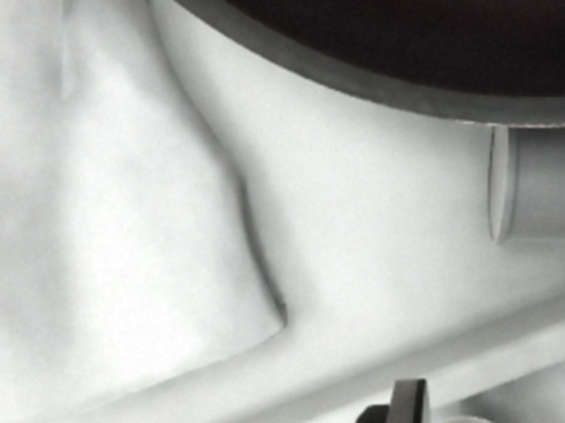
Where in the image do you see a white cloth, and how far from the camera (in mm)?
[84, 278], 258 mm

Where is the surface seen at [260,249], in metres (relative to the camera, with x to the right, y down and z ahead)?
(-0.007, 0.014, 0.278)

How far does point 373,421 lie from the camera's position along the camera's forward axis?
140 millimetres

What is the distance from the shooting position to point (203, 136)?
26.5 centimetres

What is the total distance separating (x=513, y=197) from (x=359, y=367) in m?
0.094

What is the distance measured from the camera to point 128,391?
0.254 m

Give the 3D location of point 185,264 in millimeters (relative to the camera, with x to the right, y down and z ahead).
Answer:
(-29, 17, 250)

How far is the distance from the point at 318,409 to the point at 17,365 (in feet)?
0.306

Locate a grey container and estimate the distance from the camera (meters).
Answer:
(533, 173), 0.210 meters

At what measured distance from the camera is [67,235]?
0.259m

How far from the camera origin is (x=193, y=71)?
0.905ft

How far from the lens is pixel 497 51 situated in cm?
23.5

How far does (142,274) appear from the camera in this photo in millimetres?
249

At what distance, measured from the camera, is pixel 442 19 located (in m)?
0.244
